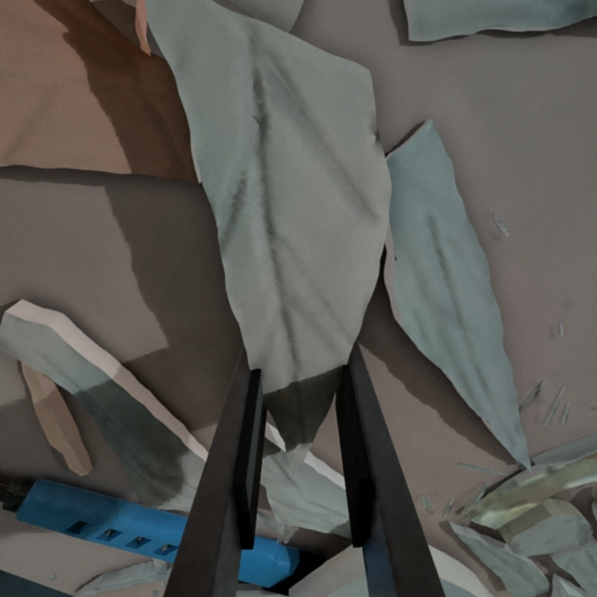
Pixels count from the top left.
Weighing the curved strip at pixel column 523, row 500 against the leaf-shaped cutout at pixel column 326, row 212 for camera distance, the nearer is the leaf-shaped cutout.
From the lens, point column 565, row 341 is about 14.3 cm away.
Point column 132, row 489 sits 18.2 cm from the camera.
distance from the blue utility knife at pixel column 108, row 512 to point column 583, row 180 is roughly 24.1 cm
